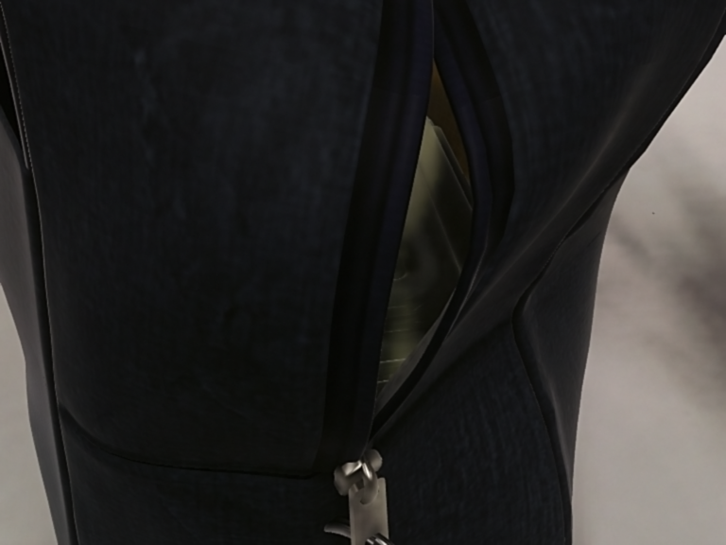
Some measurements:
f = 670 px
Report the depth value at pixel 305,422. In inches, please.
3.4 in
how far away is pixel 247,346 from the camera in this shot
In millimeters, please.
77 mm
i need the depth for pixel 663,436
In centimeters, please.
20.8 cm
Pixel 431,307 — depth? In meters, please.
0.148 m
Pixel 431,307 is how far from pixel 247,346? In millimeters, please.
76 mm
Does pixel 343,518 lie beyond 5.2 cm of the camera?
yes
